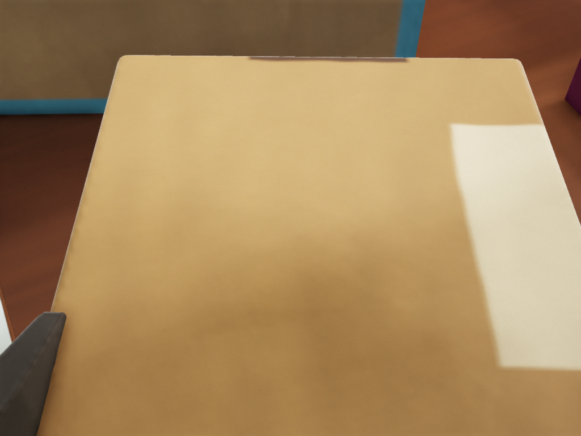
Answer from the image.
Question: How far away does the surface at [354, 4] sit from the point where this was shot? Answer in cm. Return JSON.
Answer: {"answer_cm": 26.4}

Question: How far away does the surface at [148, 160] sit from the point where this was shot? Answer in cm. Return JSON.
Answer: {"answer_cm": 11.7}

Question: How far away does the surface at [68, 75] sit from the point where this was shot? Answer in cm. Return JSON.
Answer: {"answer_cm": 28.6}

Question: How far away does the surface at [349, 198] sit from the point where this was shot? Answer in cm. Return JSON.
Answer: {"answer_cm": 11.2}

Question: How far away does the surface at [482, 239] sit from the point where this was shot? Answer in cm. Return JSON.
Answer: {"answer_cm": 10.7}

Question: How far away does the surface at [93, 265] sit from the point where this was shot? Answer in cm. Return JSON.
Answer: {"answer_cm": 10.3}

